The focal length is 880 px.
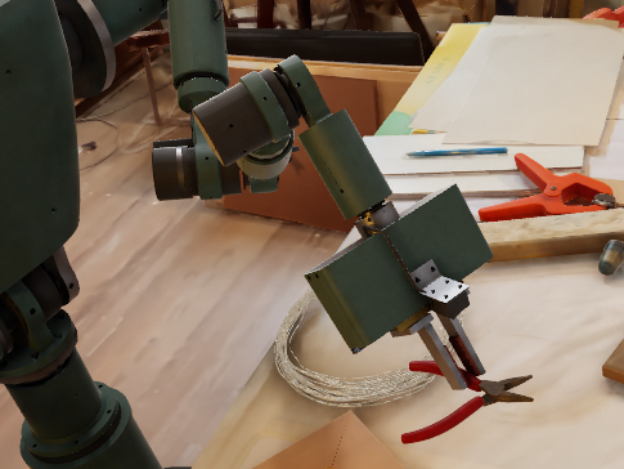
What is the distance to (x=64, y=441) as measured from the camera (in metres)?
1.22

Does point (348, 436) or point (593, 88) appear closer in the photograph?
point (348, 436)

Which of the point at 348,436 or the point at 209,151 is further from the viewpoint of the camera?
the point at 209,151

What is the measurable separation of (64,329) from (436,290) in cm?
63.1

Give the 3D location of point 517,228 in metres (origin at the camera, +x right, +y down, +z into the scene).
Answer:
(0.233, -0.007, 0.983)

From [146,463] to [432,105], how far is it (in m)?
0.68

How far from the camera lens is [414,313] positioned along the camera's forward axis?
0.73 metres

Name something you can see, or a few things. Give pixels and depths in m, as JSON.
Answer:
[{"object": "red handled pliers", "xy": [493, 392], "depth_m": 0.731}, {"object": "orange spring clamp", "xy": [573, 184], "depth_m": 1.028}, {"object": "small dark cylinder", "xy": [607, 263], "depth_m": 0.911}]

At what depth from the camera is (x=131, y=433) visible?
127.7 centimetres

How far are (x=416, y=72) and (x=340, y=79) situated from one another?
0.24 meters

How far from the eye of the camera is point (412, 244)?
28.83 inches

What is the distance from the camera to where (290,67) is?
722mm

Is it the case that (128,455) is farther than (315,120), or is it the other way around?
(128,455)

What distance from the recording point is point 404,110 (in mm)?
1323

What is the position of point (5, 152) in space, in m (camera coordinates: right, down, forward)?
(-0.321, -0.085, 0.959)

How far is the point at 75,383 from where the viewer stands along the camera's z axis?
119.8cm

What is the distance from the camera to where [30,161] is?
3.252ft

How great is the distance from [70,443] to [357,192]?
2.261ft
